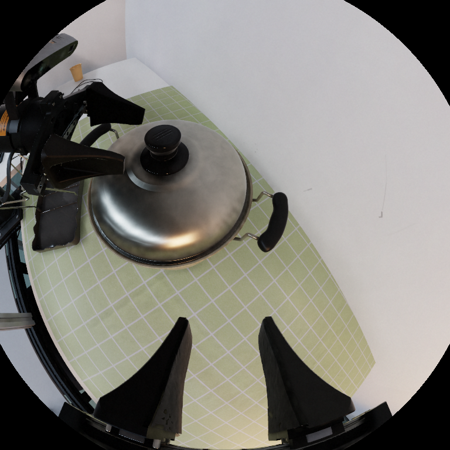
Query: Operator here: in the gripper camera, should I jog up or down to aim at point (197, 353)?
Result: down
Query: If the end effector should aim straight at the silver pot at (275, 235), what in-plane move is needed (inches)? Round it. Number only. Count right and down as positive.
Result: (2, -1)
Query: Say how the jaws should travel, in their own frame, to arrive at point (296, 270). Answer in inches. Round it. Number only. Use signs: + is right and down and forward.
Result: (6, 5, 9)
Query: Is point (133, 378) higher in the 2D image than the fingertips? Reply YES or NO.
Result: NO
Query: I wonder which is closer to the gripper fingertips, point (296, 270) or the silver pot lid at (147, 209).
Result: silver pot lid at (147, 209)
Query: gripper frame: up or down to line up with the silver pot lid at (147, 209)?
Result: up
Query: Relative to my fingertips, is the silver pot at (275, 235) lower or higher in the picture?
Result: higher
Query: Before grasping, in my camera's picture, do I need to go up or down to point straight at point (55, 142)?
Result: up
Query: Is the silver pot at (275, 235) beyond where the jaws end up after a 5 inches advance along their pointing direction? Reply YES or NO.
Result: NO
